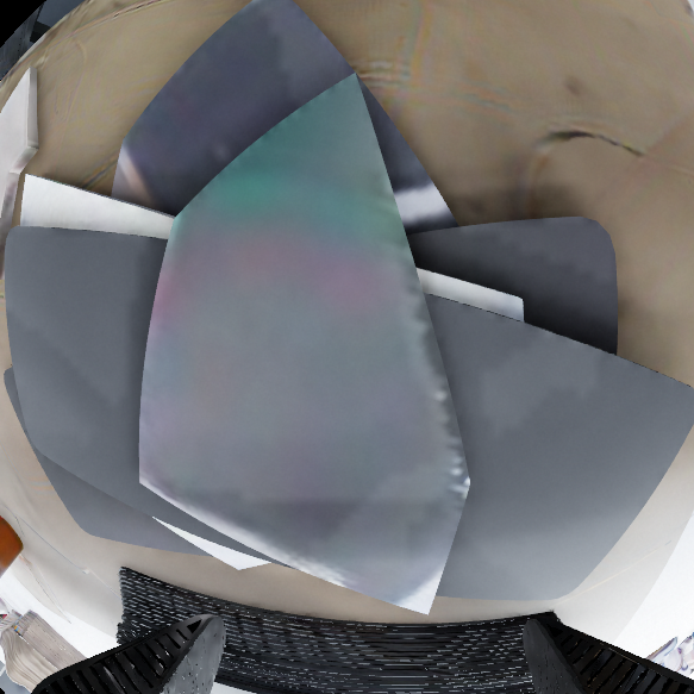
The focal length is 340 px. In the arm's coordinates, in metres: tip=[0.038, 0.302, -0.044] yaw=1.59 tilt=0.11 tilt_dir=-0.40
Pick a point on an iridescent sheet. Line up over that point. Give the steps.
Iridescent sheet: at (237, 380)
Where the gripper would land: (378, 536)
Error right in the image ≈ -0.038 m
Error up in the image ≈ 0.055 m
Image right, in the arm's axes = (cos(yaw), sin(yaw)) = (cos(1.59), sin(1.59)) = (-0.019, 1.000)
Image up, in the arm's axes = (-sin(yaw), cos(yaw)) = (-1.000, -0.019)
Move = error right × image right + error up × image up = -0.038 × (-0.019, 1.000) + 0.055 × (-1.000, -0.019) = (-0.054, -0.039) m
Target = tip + move = (0.038, 0.302) + (-0.054, -0.039) = (-0.016, 0.263) m
Length of the move = √((-0.054)² + (-0.039)²) = 0.067 m
Lined up to begin with (within 0.02 m)? 0.067 ≥ 0.02, so no
